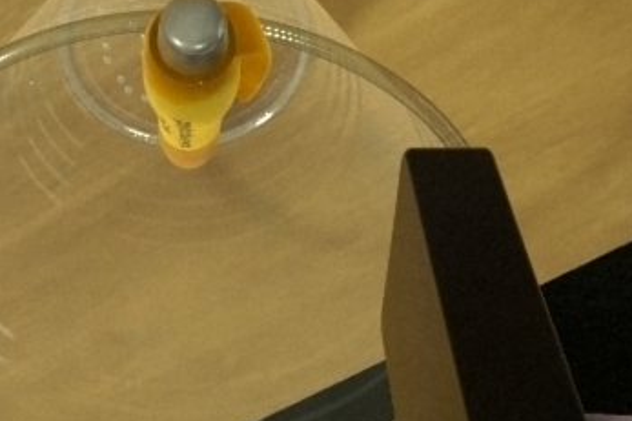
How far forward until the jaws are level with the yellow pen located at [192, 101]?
Roughly 0.022 m ahead of the tips.

